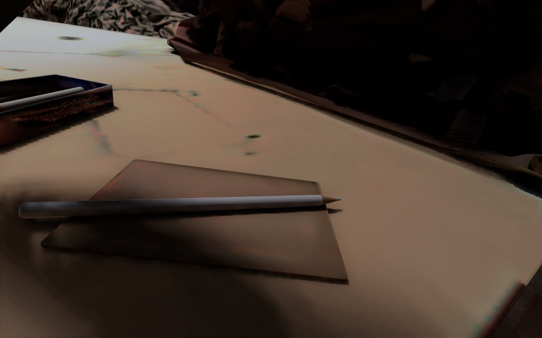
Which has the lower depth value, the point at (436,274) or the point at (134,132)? the point at (436,274)
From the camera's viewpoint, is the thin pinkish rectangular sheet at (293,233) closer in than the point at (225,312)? nope
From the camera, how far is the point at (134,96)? 11.9 inches
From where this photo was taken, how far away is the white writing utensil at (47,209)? 4.8 inches
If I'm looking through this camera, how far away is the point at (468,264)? 6.4 inches
